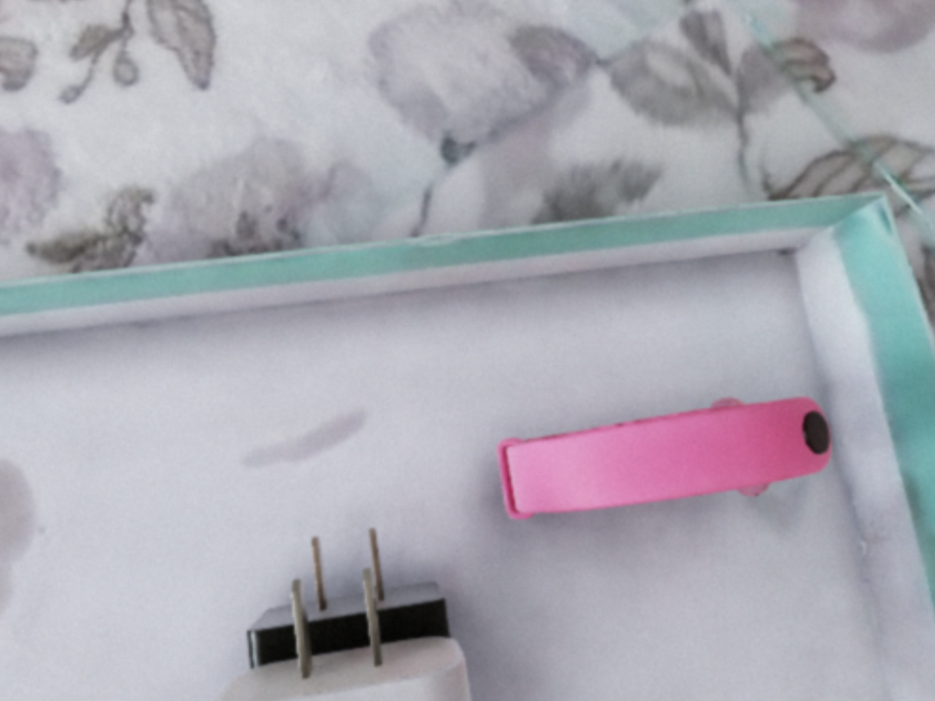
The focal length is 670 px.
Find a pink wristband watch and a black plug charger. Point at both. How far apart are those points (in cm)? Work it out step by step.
Pink wristband watch: at (618, 468), depth ~ 12.9 cm
Black plug charger: at (426, 620), depth ~ 13.6 cm
Difference across the image ~ 4.9 cm
Depth difference = 13.6 - 12.9 = 0.7 cm
Total distance = sqrt(difference across the image**2 + depth difference**2) = sqrt(4.9**2 + 0.7**2) = 4.9 cm
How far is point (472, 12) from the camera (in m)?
0.195
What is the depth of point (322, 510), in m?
0.166
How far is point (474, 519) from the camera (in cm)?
16.9
